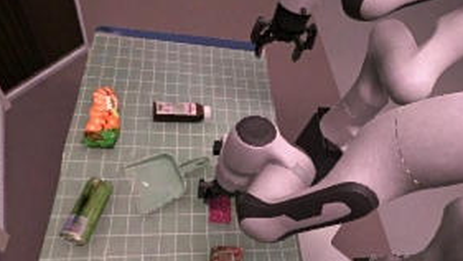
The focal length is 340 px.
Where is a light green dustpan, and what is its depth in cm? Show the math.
Position in the image: (165, 172)
Opposite edges: (132, 190), (209, 162)
Size in the image = sqrt((209 - 132)^2 + (190 - 162)^2) = 82 px
Real size ≈ 20.5 cm
Distance from the camera = focal length * real size / size in the image = 340 * 20.5 / 82 = 85.0 cm
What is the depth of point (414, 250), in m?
1.78
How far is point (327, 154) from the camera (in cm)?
113.7
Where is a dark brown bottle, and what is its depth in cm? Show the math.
Position in the image: (191, 111)
Opposite edges: (153, 111), (204, 113)
Size in the image = sqrt((204 - 153)^2 + (113 - 111)^2) = 51 px
Real size ≈ 14.1 cm
Distance from the camera = focal length * real size / size in the image = 340 * 14.1 / 51 = 94.0 cm
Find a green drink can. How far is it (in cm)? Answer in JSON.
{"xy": [99, 189], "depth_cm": 77.4}
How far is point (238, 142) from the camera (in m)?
0.56
